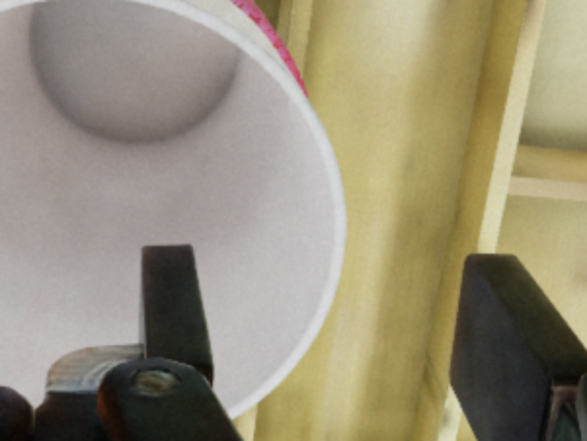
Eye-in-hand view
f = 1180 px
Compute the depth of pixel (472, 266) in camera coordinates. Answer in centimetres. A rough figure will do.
17 cm
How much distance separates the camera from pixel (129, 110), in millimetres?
368 mm
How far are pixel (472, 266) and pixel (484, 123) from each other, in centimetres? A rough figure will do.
21 cm
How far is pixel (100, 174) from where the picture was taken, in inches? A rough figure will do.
14 in
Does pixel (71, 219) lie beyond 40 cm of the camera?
no
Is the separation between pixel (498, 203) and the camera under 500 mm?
yes
